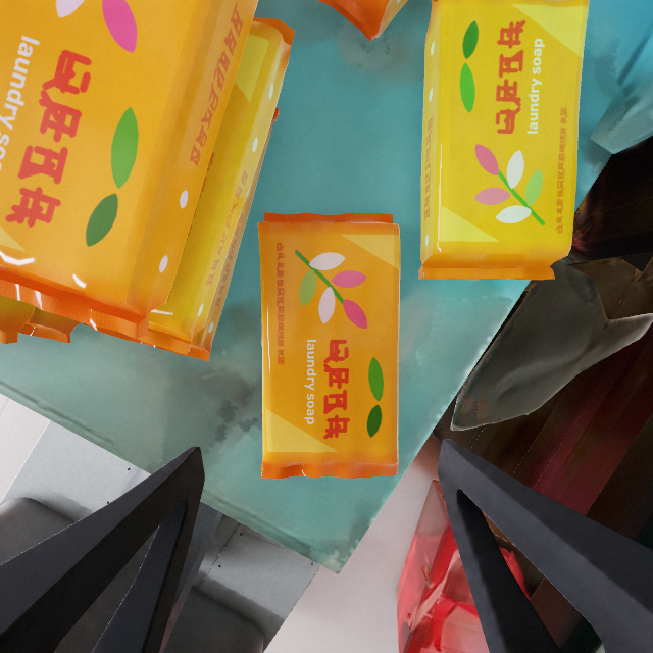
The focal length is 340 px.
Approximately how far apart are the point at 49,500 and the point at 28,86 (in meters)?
0.680

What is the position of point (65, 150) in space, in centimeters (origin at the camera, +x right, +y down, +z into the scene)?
(-6.7, -4.5, 8.7)

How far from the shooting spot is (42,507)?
1.763 ft

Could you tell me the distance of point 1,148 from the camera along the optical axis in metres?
0.086

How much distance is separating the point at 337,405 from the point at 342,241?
7.3 cm

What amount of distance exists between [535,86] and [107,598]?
0.521 m

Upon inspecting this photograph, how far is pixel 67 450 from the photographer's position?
0.539m

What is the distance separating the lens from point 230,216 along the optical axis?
0.424ft

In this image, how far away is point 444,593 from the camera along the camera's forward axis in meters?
0.609

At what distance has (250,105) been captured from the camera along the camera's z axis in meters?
0.116

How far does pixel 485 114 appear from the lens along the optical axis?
0.146 metres

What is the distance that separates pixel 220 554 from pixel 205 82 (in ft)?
2.160

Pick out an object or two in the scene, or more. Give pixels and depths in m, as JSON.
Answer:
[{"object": "orange soap package", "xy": [346, 297], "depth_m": 0.149}]

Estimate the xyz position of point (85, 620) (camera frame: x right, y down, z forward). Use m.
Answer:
(-0.221, 0.270, 0.311)

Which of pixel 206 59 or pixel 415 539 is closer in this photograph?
pixel 206 59

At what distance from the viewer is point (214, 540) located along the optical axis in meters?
0.560

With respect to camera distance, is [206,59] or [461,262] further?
[461,262]

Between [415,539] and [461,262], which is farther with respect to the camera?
[415,539]
